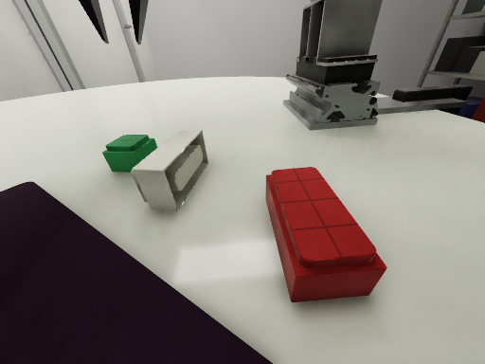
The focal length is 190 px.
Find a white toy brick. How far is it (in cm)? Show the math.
Position in the image: (188, 155)
Edges: (158, 147), (192, 189)
Span in the image = sqrt((192 - 158)^2 + (189 - 147)^2) = 54 px
Actual span ≈ 3.7 cm
Depth = focal length * actual span / span in the image = 190 * 3.7 / 54 = 13.0 cm
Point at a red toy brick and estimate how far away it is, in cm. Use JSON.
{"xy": [332, 268], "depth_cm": 6.4}
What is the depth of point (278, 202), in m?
0.093
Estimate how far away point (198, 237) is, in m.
0.104
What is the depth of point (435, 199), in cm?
11.6
